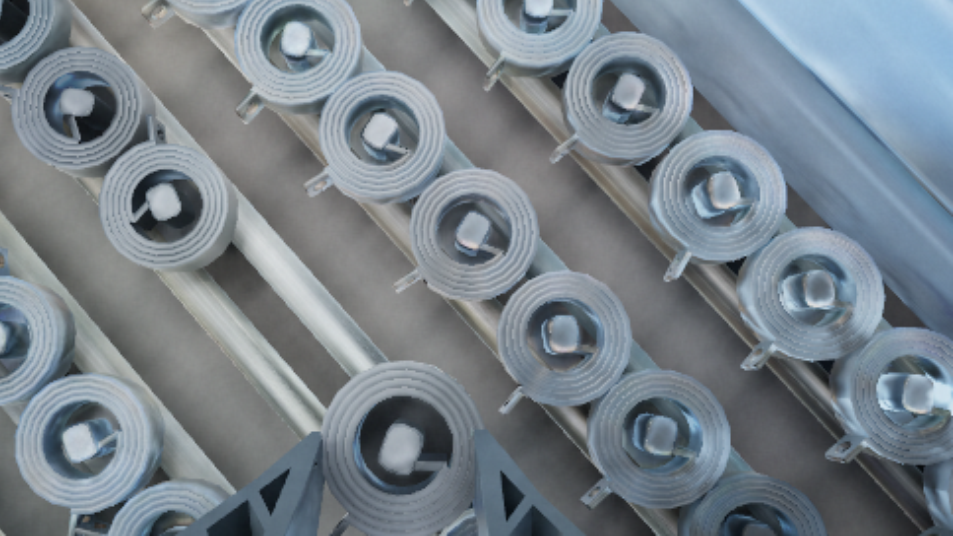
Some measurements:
Counting only the direction the gripper points, the silver metal spiral spring near column 406, row 162 is ahead of the jaw tips by 1.8 inches.
